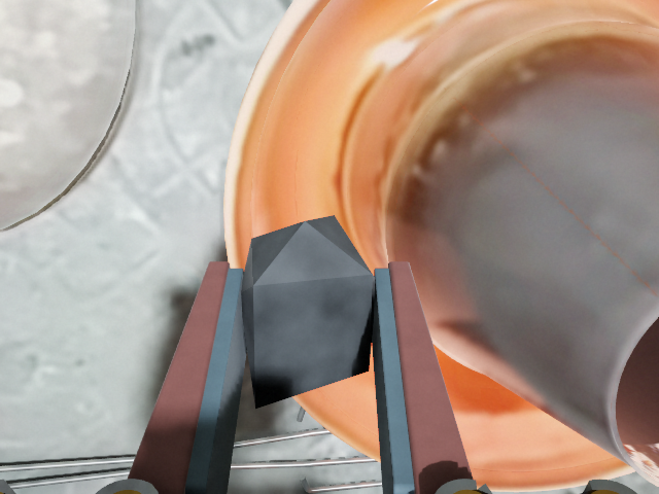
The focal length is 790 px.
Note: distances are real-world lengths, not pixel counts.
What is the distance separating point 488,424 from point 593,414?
0.21m

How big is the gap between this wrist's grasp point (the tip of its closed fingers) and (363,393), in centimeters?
27.0

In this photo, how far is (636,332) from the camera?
0.23m

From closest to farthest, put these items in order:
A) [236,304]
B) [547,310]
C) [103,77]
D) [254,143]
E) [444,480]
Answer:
1. [444,480]
2. [236,304]
3. [547,310]
4. [254,143]
5. [103,77]

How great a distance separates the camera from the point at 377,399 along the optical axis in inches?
6.02

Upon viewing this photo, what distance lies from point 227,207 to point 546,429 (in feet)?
0.76

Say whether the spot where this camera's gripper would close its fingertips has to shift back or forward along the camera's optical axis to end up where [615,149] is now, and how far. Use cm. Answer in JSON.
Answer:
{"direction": "forward", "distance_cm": 10.2}

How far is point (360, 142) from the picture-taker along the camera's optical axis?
1.301 ft

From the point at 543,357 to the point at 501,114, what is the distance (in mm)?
99

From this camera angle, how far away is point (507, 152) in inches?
11.71

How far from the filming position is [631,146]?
0.27 m

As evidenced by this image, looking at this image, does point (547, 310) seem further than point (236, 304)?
Yes

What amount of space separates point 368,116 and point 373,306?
0.24 metres

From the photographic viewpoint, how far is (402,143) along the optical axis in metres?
0.36

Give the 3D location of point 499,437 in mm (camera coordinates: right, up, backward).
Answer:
(97, -108, -448)

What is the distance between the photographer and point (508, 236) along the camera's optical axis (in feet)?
0.93

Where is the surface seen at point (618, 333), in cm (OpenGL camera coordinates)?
(8.6, -2.6, -23.5)

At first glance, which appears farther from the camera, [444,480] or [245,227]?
[245,227]

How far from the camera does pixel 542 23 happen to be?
35.0cm

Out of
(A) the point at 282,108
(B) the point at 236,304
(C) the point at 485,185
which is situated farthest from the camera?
(A) the point at 282,108

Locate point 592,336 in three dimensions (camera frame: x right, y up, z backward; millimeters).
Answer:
(81, -27, -244)

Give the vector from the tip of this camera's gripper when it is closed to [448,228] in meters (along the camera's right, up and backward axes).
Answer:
(0.052, 0.020, -0.146)

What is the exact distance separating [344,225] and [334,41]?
0.321 ft

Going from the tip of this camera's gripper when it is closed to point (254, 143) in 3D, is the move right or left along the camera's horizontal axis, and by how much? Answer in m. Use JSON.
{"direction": "left", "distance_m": 0.028}

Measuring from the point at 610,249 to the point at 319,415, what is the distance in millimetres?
198

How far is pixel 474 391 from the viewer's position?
0.46 meters
